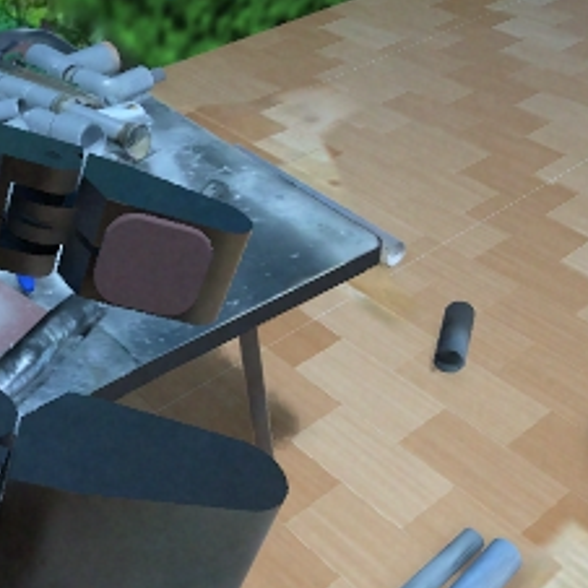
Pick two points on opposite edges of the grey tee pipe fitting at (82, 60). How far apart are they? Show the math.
Actual size: about 8.4 cm
Edge pixels: (28, 63), (119, 59)
Size in the image = sqrt((119 - 28)^2 + (63 - 59)^2) = 91 px
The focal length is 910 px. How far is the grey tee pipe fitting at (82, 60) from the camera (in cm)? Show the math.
Depth = focal length * actual size / size in the image = 910 * 8.4 / 91 = 84.0 cm
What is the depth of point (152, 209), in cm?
25.6
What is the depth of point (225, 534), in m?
0.168
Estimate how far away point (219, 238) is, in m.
0.262
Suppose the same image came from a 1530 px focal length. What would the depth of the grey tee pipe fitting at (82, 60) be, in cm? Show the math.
Depth = focal length * actual size / size in the image = 1530 * 8.4 / 91 = 141.2 cm
